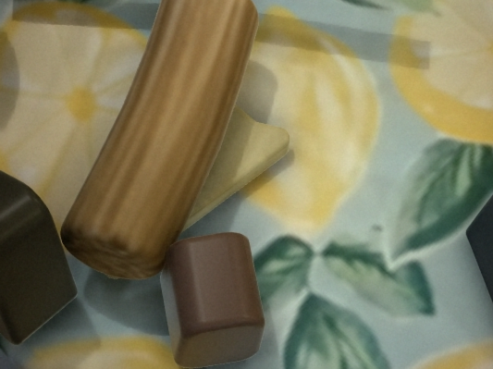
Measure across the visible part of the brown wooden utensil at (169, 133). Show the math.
Physical size ~ 3.3 cm
Edges: (119, 111), (217, 154)
Size in the image = sqrt((217 - 119)**2 + (154 - 111)**2) = 107 px
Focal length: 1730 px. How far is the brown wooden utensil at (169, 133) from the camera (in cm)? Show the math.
Depth = focal length * physical size / size in the image = 1730 * 3.3 / 107 = 53.4 cm
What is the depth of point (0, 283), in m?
0.497
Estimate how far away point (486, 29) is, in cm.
59.2
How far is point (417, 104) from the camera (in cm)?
57.9
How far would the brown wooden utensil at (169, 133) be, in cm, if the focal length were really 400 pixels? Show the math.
Depth = focal length * physical size / size in the image = 400 * 3.3 / 107 = 12.3 cm
